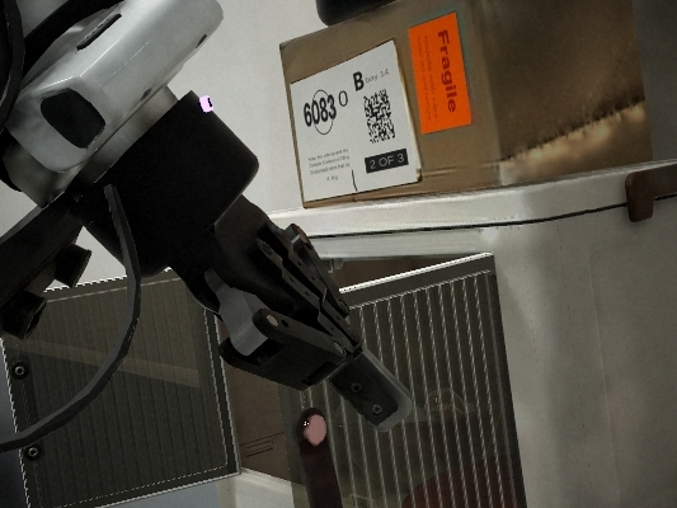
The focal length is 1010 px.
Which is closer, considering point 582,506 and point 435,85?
point 582,506

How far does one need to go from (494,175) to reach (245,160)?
1.120ft

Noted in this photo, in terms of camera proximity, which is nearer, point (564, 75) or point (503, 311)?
point (503, 311)

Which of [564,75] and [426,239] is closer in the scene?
[426,239]

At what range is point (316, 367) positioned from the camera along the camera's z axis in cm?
42.7

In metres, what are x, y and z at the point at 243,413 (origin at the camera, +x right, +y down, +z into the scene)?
(-0.095, 0.159, 1.007)

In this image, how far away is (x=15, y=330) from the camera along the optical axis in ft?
1.375

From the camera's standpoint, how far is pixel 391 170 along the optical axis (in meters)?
0.814

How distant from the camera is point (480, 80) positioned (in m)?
0.721

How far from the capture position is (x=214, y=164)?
410 mm

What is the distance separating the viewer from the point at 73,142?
0.374m

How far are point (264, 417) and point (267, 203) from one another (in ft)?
1.634

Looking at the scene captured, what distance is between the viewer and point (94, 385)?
32.8 cm

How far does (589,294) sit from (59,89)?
14.77 inches

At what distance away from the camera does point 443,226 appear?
0.659 meters

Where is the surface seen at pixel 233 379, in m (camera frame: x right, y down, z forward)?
(-0.105, 0.124, 1.000)

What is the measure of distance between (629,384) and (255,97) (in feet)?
2.969
